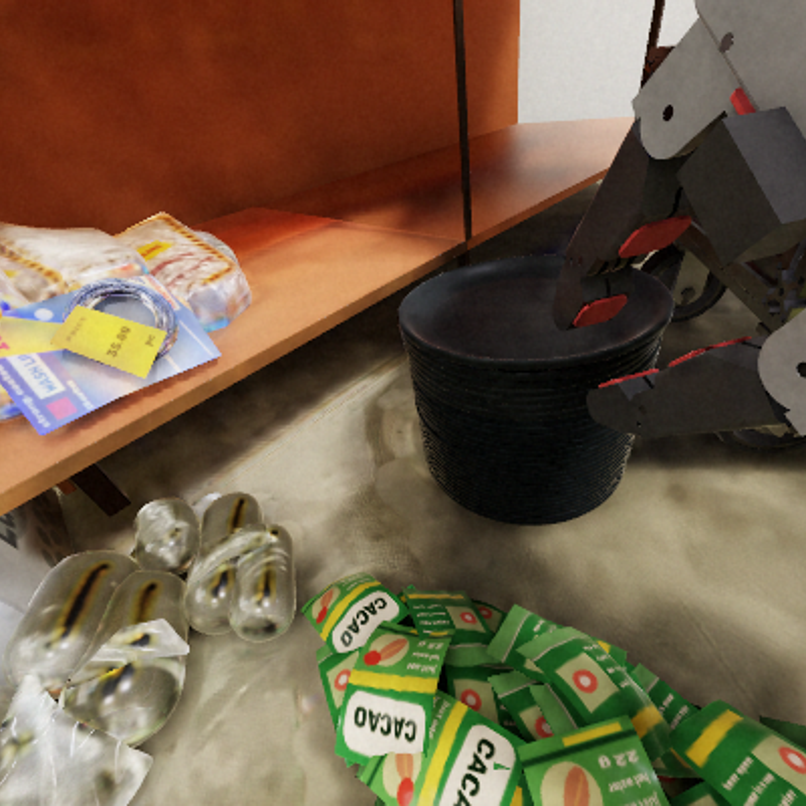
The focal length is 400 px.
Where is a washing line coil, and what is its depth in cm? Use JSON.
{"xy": [61, 347], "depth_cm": 36.7}
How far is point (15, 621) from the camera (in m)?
0.34
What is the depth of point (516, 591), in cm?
41.2
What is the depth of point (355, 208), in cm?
91.1
